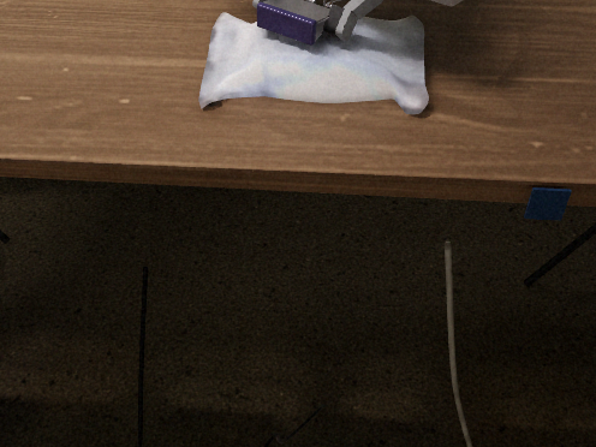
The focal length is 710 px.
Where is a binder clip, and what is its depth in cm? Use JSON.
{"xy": [276, 15], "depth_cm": 47.8}
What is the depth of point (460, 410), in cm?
95.3
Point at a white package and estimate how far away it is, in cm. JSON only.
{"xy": [274, 66], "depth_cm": 48.7}
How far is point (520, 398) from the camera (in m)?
1.328
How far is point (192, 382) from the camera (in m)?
1.346
